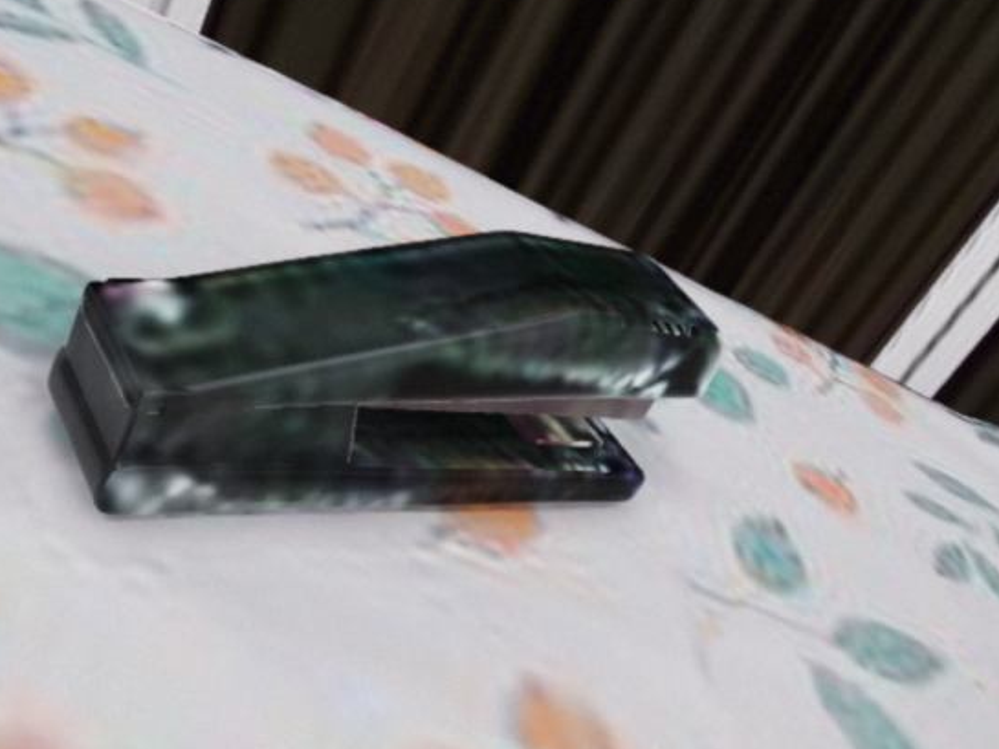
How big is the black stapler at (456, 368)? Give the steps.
Actual size ~ 12.3 cm
Edges: (47, 380), (720, 361)
Size in pixels = sqrt((720 - 47)**2 + (380 - 361)**2) = 673 px
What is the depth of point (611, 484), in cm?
23.2
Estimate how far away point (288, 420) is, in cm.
17.1
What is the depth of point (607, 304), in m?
0.199
